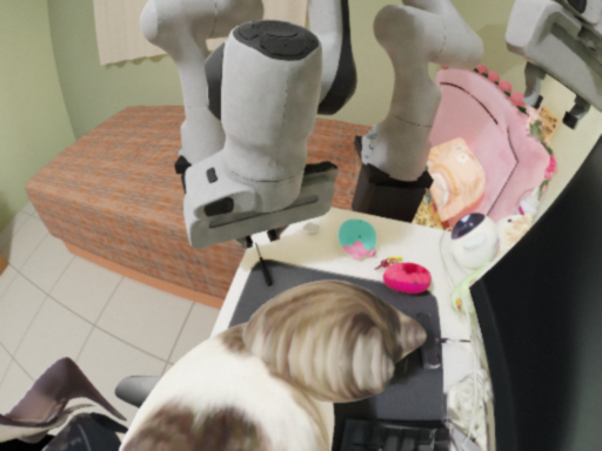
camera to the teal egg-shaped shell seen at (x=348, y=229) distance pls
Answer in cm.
44.0 centimeters

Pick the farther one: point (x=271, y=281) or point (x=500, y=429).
point (x=271, y=281)

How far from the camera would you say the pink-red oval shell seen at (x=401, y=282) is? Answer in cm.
35.7 centimeters

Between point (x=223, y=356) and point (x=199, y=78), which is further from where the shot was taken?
point (x=199, y=78)

